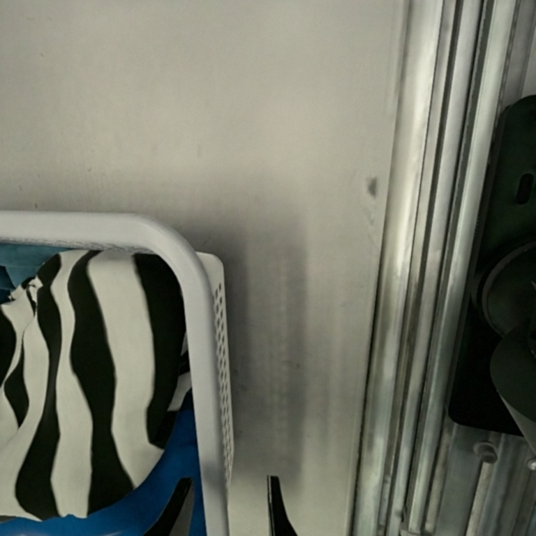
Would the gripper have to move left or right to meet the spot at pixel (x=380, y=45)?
right

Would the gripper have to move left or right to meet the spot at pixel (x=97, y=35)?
left

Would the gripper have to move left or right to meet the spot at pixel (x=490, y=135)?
right

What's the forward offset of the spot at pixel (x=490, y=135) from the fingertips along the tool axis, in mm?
20 mm

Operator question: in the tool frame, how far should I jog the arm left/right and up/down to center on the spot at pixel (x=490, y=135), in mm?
right by 142 mm; up by 188 mm

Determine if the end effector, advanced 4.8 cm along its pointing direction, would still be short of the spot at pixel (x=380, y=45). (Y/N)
N

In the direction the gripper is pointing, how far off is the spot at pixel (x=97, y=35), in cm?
6.6 cm

